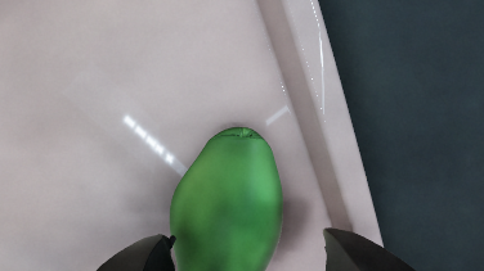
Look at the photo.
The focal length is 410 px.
From the end effector fingertips to the point at <391, 50> it is 6.4 cm.
The horizontal offset in the image from the tool tip to the point at <210, 121> is 1.0 cm left.
The axial distance from the jaws to the point at <210, 121> is 1.2 cm.
